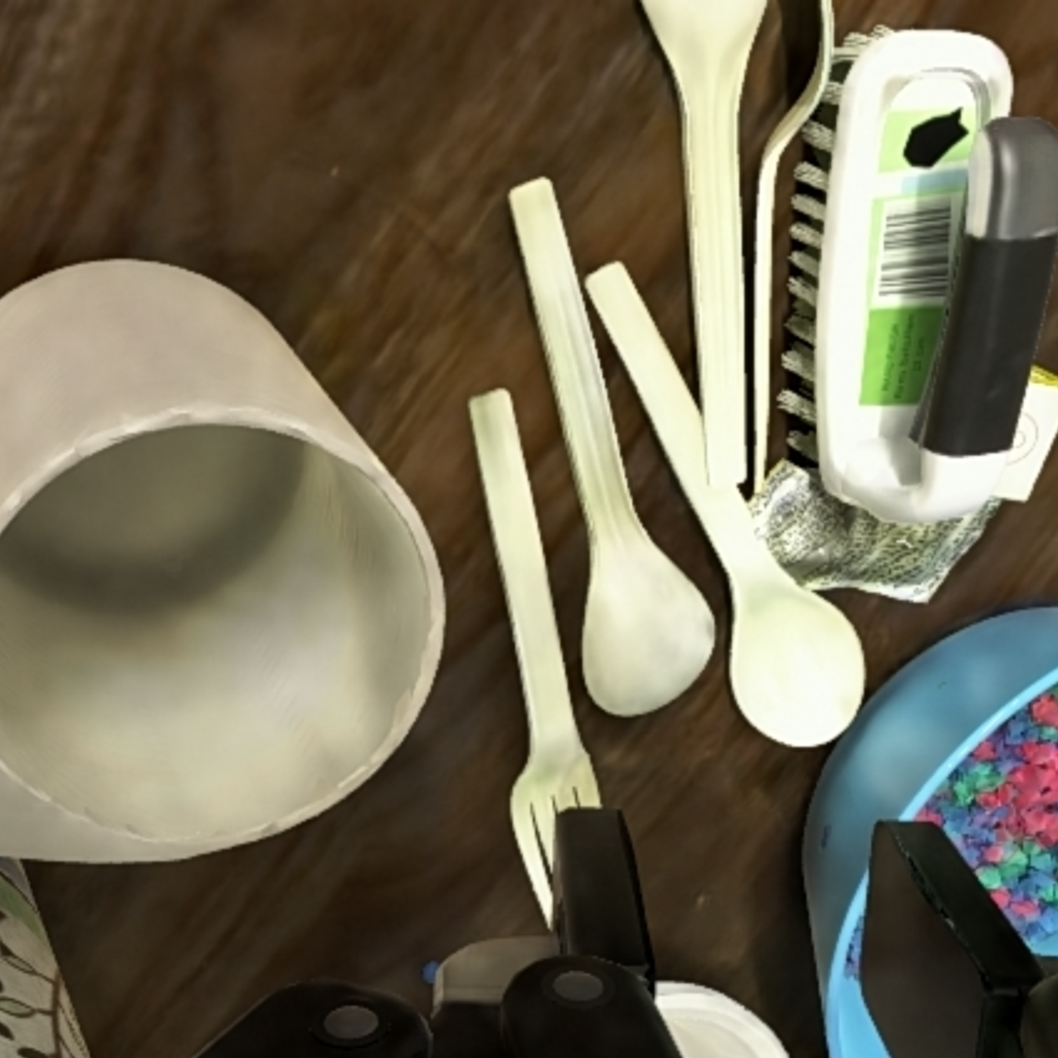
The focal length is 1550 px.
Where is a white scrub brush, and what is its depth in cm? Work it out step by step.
Position in the image: (964, 314)
Endpoints: (898, 524), (943, 30)
Size in pixels = √((943 - 898)² + (524 - 30)²) = 496 px
Real size ≈ 10.4 cm
Depth = focal length · real size / size in pixels = 1550 · 10.4 / 496 = 32.5 cm
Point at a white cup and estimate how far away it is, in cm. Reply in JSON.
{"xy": [185, 583], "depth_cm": 34.1}
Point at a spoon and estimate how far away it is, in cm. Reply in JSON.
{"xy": [658, 618], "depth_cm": 38.7}
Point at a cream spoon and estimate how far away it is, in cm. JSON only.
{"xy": [710, 51], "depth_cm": 33.2}
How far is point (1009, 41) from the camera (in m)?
0.363
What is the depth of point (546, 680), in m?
0.384
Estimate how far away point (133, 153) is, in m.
0.309
